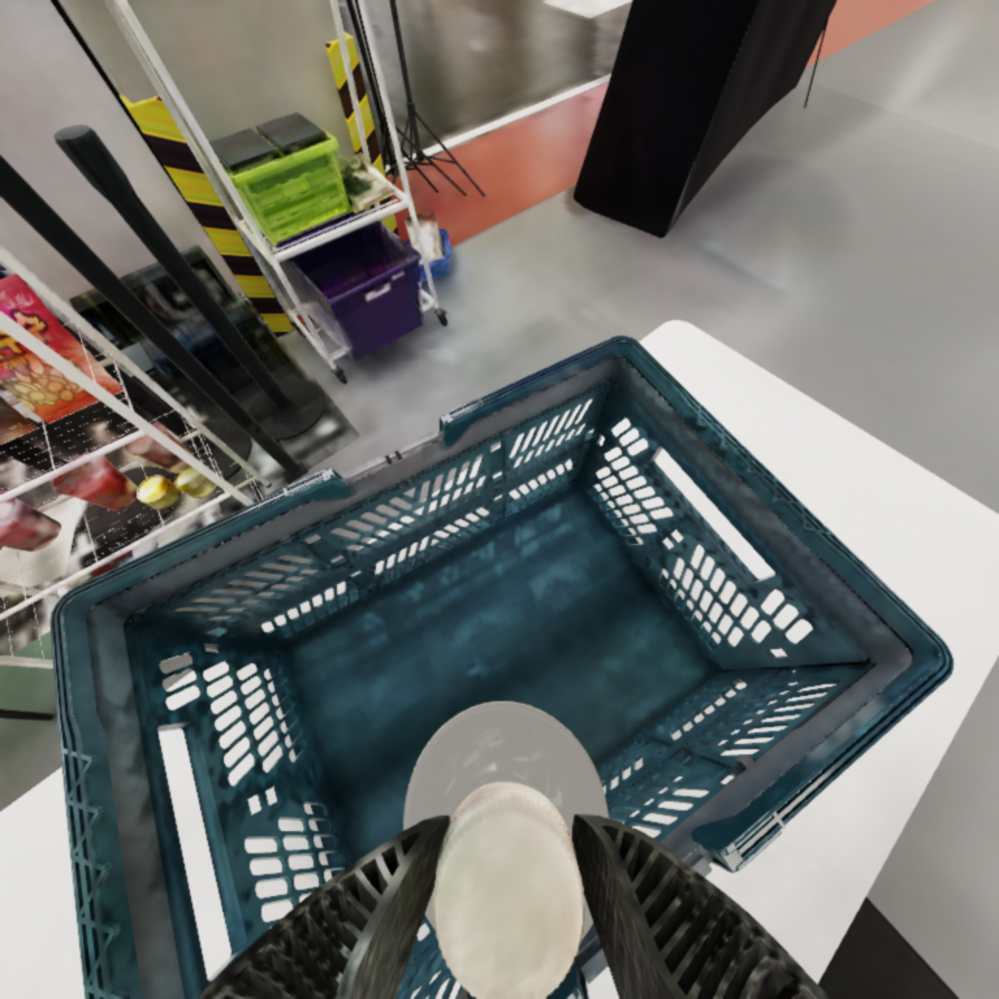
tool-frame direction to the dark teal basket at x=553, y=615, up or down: down
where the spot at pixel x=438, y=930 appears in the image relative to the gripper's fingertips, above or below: below
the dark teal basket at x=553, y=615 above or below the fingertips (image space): above
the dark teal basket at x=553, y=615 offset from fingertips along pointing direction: 35 centimetres
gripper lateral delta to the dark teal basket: 6 centimetres right
